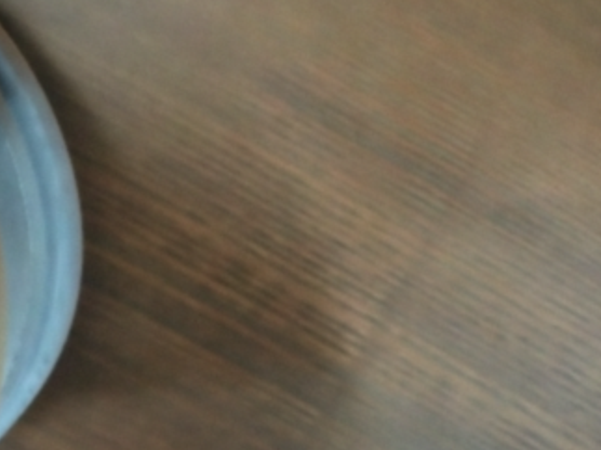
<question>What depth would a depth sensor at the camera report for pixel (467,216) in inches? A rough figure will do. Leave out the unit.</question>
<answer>8</answer>
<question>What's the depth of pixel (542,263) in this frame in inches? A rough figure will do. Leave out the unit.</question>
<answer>8</answer>
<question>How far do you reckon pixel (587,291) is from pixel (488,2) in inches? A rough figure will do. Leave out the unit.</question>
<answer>3</answer>
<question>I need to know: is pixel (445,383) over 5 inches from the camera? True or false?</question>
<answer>True</answer>
